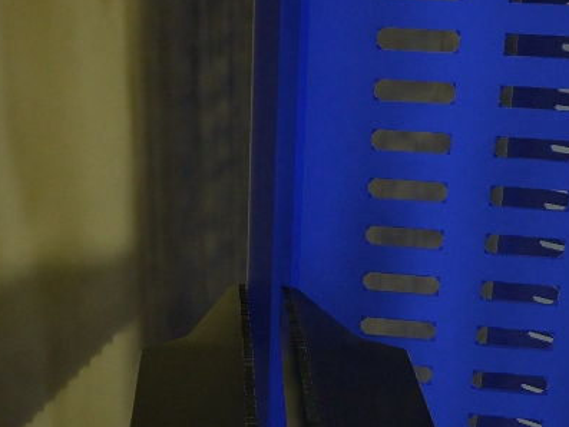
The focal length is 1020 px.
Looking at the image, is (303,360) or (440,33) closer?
(303,360)

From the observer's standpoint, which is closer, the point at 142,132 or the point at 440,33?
the point at 142,132

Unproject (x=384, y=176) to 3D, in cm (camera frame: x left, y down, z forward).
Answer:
(-1.5, -0.5, 15.3)

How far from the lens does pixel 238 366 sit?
0.382ft

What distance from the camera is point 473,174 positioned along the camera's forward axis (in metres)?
0.152

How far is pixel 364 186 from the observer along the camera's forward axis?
15.4 centimetres

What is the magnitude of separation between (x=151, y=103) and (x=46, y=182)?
26 millimetres

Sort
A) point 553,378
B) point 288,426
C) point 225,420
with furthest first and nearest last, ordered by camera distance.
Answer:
point 553,378, point 288,426, point 225,420

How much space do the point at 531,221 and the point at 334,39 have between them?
0.130ft

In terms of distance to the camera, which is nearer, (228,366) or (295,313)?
(228,366)

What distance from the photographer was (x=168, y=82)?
15.4 centimetres

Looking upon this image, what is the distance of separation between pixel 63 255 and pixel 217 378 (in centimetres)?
3.5

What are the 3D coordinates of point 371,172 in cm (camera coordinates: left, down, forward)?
(-1.3, -0.6, 15.3)

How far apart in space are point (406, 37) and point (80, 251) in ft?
0.468

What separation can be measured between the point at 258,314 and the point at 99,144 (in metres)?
0.034

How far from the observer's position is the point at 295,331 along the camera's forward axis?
0.127m

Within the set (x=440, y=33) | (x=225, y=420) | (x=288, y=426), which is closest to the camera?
(x=225, y=420)

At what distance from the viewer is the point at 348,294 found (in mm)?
159

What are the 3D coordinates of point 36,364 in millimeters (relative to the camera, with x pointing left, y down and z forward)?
(33, 20, 135)

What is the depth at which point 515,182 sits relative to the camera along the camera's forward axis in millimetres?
151

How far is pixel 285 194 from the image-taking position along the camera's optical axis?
0.162 meters

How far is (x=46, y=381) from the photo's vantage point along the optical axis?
0.452 feet

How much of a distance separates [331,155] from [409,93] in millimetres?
122
